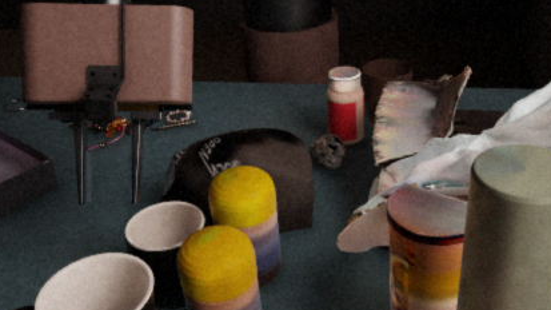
the tall black mug seen at column 99, row 291 to the tall pale tumbler seen at column 515, row 283 straight line: 12 inches.
distance from camera to the tall black mug seen at column 99, row 291: 18 inches.
the point at column 398, row 154–the point at column 320, row 88 distance: 15 inches.
depth order the point at column 398, row 154 vs the point at column 502, row 213 - farther: The point at column 398, row 154.
camera range to the point at column 467, row 124: 26 inches.
the point at column 320, row 88 depth from viewpoint: 37 inches.
depth reading for the point at column 342, row 68: 30 inches.
